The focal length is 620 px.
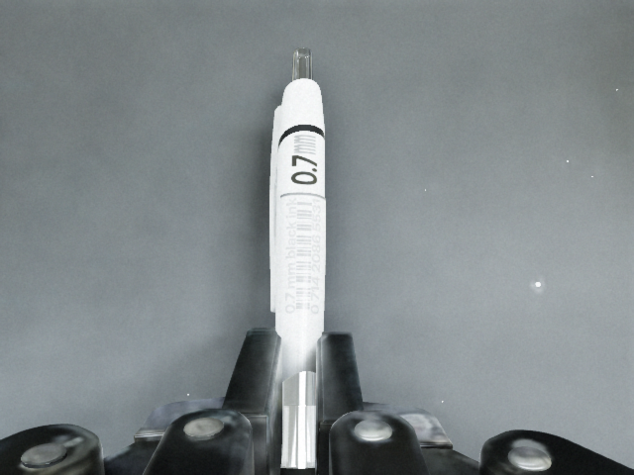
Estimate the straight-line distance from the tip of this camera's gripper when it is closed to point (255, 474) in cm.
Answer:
3.7

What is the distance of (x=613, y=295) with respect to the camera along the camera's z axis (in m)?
0.146

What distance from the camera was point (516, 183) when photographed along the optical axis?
152 millimetres

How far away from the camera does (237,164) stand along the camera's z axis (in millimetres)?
153

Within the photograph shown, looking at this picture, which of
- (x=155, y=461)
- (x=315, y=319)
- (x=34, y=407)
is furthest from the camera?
(x=34, y=407)

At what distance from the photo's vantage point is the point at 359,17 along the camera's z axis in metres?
0.160

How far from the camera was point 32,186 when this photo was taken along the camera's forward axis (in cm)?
15.2

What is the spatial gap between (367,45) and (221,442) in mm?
115

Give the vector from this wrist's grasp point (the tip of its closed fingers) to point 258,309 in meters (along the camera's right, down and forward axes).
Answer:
(-0.010, -0.012, 0.021)

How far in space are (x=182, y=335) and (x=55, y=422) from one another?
34 millimetres

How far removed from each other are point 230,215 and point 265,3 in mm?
57

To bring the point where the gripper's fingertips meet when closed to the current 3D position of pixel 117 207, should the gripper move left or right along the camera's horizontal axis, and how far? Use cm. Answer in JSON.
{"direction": "left", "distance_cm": 4.5}

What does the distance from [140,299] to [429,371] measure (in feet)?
0.230

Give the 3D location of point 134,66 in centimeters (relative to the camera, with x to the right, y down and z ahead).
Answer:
(-4.7, -4.4, 15.8)

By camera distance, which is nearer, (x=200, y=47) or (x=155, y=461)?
(x=155, y=461)

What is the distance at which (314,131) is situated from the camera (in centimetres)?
12.6

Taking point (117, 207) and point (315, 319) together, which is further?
point (117, 207)

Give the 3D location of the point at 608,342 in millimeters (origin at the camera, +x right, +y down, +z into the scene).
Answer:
(68, 25, 144)

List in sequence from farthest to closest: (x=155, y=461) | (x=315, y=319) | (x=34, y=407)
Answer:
(x=34, y=407) > (x=315, y=319) > (x=155, y=461)

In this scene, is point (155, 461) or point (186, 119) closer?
point (155, 461)

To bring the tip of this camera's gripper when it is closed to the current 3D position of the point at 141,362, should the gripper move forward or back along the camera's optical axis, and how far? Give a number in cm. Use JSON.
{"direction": "forward", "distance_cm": 1.9}

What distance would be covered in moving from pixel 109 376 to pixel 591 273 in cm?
11.6

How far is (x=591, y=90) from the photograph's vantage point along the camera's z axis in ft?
0.512

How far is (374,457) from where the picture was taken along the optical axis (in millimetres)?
74

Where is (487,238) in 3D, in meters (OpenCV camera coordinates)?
(0.041, 0.000, 0.149)

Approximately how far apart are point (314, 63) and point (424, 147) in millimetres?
36

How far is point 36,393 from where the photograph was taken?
0.467 ft
